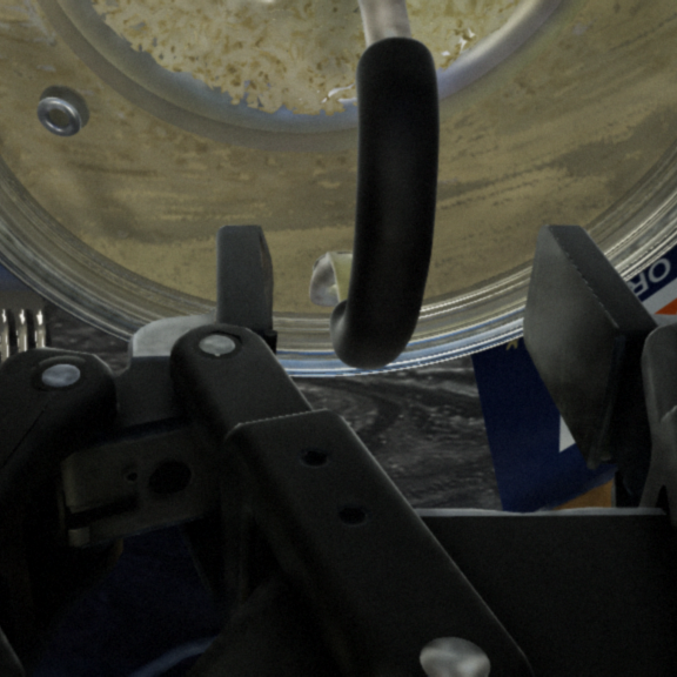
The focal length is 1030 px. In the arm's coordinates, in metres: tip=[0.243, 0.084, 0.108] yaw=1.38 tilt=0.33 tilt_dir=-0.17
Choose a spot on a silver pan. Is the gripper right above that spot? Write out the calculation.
Silver pan: pixel (9, 259)
Spot straight below the gripper: (372, 149)
Gap right in the image ≈ -0.074 m
Gap up in the image ≈ -0.042 m
Image right, in the arm's axes = (cos(yaw), sin(yaw)) = (cos(1.38), sin(1.38)) = (0.190, 0.982)
Image up, in the arm's axes = (-sin(yaw), cos(yaw)) = (-0.982, 0.190)
Move = gap right · image right + gap up · image up = -0.074 · (0.190, 0.982) + (-0.042) · (-0.982, 0.190) = (0.027, -0.081) m
New position = tip + move = (0.243, 0.084) + (0.027, -0.081) = (0.270, 0.003) m
Distance to move = √(0.027² + (-0.081)²) = 0.085 m
Lined up (within 0.02 m)? 0.085 ≥ 0.02, so no
